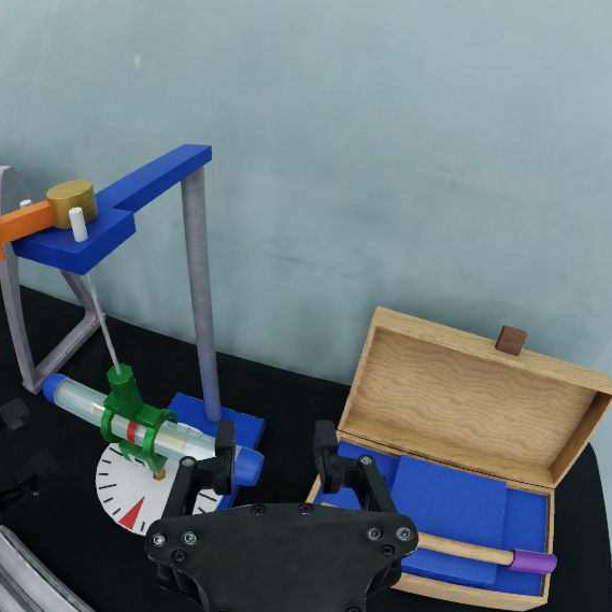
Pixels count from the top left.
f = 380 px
A string stretched from the clear tube at (58, 394) to the rod at (526, 561) would measure 40.4 centimeters.
As for the spot at (275, 394) and the rod at (526, 561), the farther away is the spot at (275, 394).
The image puts the clear tube at (58, 394) at a depth of 23.0 centimeters.
The camera is separated from the stand at (73, 211) by 11.5 centimeters.
From the viewpoint of this photo, the spot at (388, 455) is 36.2 centimeters away.
Between the spot at (388, 455) and the stand at (73, 211), the distance is 35.1 centimeters.
The z-distance from the camera to the spot at (453, 460) is 34.8 centimeters.
